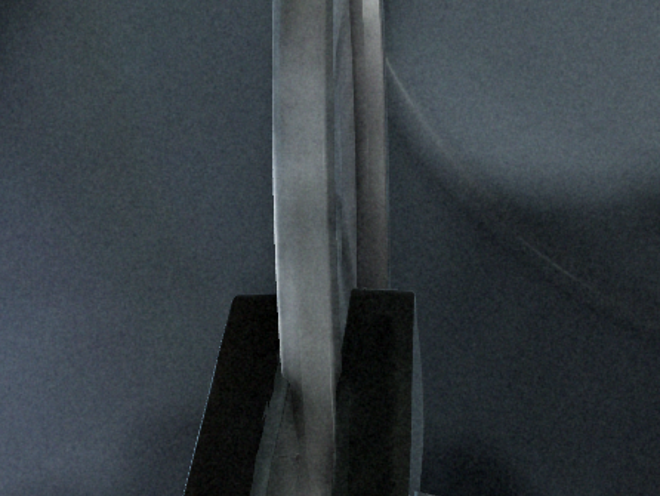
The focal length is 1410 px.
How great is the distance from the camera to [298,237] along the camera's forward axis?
12.7cm

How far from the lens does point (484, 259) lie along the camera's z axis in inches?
10.22

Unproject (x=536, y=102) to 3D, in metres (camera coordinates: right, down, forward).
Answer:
(0.036, -0.025, 0.244)

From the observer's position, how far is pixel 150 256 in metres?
0.22

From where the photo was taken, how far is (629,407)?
24.8 cm

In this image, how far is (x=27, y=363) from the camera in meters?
0.20

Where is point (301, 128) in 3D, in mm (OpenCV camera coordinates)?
(-3, -11, 127)

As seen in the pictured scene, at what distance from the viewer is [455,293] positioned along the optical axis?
0.831 ft

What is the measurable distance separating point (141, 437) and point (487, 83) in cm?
8.6

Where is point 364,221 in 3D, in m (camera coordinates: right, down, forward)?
(0.006, -0.004, 0.237)

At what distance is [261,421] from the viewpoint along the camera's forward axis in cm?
12.8

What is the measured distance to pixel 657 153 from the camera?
0.782 ft

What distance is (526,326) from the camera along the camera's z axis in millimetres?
256
